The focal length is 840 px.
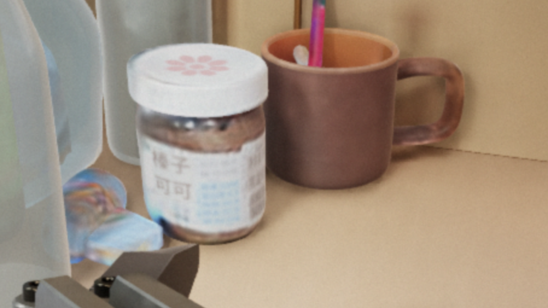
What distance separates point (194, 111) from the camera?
1.532 ft

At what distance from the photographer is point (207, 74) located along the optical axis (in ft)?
1.59

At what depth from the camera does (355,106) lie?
55.3 cm

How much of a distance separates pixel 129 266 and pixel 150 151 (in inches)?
12.39

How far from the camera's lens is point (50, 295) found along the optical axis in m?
0.15

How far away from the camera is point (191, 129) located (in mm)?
476

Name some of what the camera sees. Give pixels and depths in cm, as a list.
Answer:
- brown mug (318, 125): 55.7 cm
- pink pen (318, 42): 60.0 cm

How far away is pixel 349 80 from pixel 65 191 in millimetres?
193

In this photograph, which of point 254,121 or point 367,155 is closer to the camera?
point 254,121

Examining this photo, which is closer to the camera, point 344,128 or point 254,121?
point 254,121

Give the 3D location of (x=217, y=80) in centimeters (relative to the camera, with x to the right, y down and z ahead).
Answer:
(-3.2, -4.2, 47.4)

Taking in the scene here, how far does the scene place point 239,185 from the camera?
49.7 cm

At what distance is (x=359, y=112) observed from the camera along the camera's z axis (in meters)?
0.56

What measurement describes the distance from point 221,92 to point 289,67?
0.10 meters

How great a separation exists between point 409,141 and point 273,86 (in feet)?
0.38

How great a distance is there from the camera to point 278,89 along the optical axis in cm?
56.3

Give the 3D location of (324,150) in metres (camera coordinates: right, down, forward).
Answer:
(0.034, -0.002, 0.563)

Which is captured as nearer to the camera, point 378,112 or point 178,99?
point 178,99
